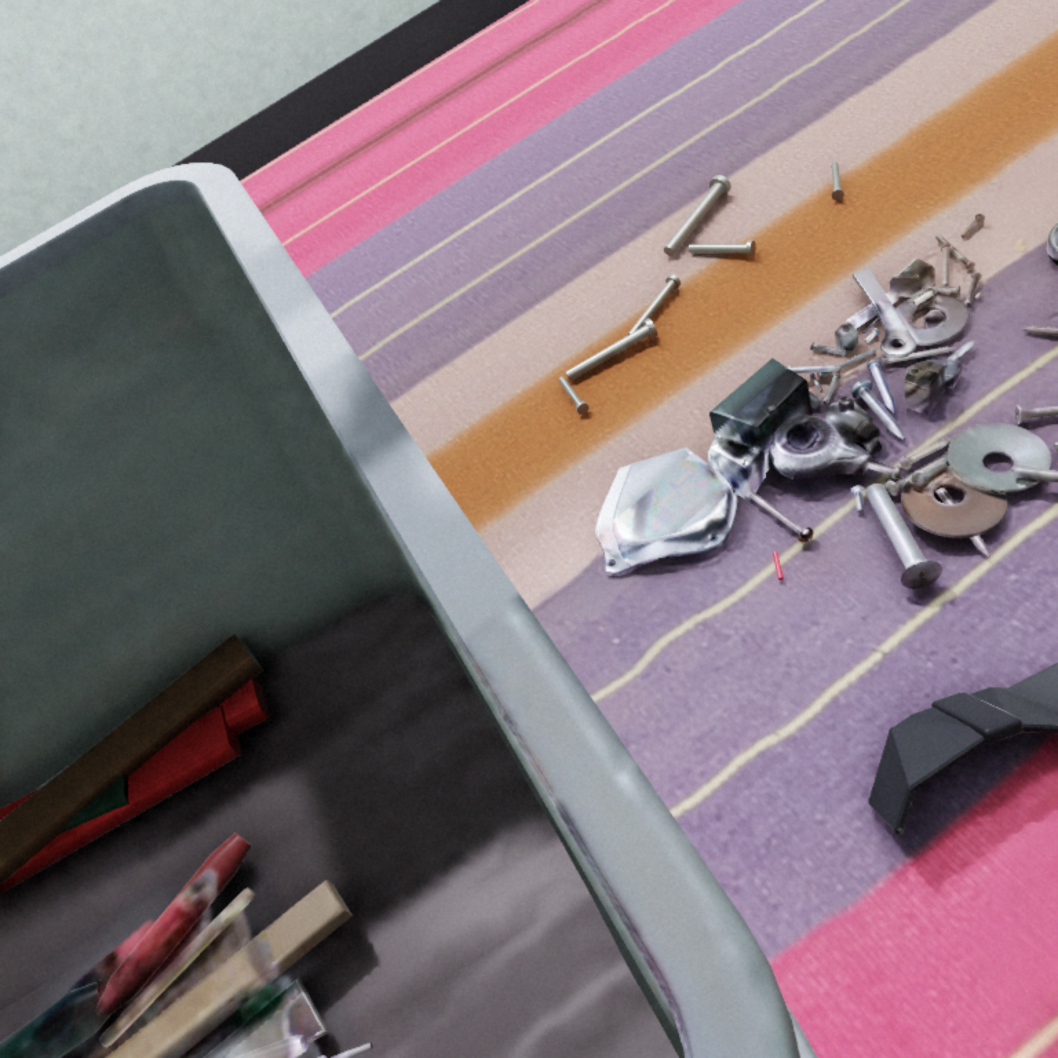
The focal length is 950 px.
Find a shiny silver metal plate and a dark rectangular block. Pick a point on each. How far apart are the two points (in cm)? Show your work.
Shiny silver metal plate: at (686, 493), depth ≈ 31.3 cm
Dark rectangular block: at (737, 413), depth ≈ 31.2 cm
Gap in the image plane ≈ 3.1 cm
Depth gap = 31.3 - 31.2 = 0.1 cm
Distance = √(gap in the image plane² + depth gap²) = √(3.1² + 0.1²) = 3.1 cm
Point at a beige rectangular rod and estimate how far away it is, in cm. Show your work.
Pixel: (314, 923)
Edges: (217, 967), (245, 1002)
Size in pixels = √((245 - 217)² + (1002 - 967)²) = 45 px
Physical size ≈ 1.1 cm
Distance from the camera = focal length × physical size / size in pixels = 950 × 1.1 / 45 = 23.2 cm
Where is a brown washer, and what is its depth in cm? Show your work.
Pixel: (987, 503)
Edges: (906, 482), (995, 527)
Size in pixels = √((995 - 906)² + (527 - 482)²) = 100 px
Physical size ≈ 2.9 cm
Distance from the camera = focal length × physical size / size in pixels = 950 × 2.9 / 100 = 27.6 cm
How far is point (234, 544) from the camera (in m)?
0.271
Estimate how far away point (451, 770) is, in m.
0.254
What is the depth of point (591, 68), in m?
0.540
